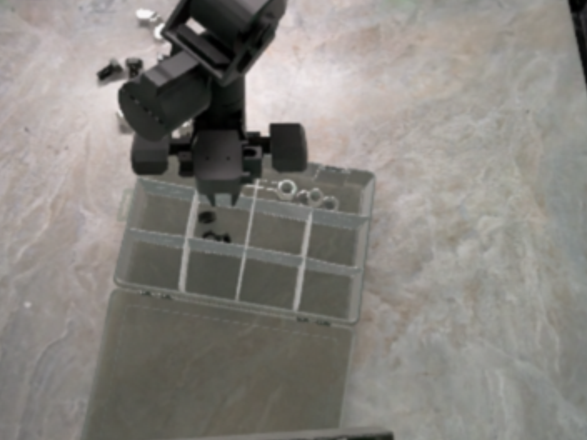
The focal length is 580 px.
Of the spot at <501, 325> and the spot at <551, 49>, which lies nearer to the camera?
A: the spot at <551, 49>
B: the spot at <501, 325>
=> B
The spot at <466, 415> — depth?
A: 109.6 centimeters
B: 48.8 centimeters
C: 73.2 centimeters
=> C
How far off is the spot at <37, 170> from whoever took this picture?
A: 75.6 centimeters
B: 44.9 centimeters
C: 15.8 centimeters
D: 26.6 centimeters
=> A
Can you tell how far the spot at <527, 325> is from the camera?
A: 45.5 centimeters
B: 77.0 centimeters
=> B
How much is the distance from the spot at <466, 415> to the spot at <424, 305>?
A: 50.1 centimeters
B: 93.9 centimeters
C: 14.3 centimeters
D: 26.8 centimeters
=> C
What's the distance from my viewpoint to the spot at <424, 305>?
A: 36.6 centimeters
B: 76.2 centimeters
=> B
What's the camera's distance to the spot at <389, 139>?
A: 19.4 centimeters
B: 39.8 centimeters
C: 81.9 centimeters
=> C
